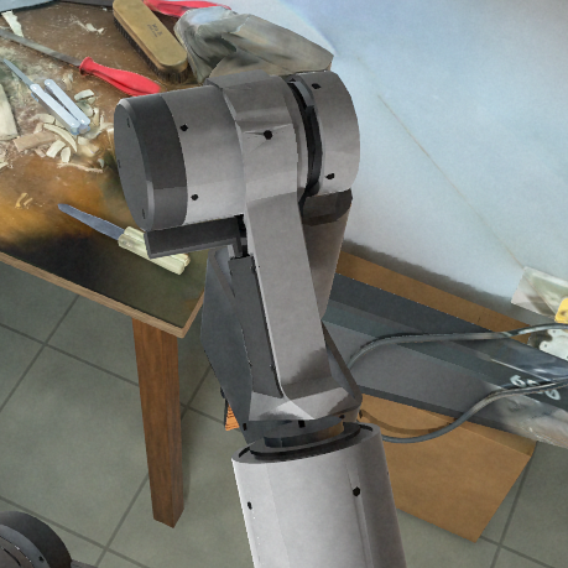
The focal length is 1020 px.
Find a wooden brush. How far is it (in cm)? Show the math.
Pixel: (145, 27)
Endpoints: (136, 51), (165, 27)
Size in pixels = √((165 - 136)² + (51 - 27)²) = 38 px
Physical size ≈ 5.0 cm
Depth = focal length · physical size / size in pixels = 1020 · 5.0 / 38 = 134.2 cm
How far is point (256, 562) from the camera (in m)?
0.477
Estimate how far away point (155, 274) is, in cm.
114.8
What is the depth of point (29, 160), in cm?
122.8
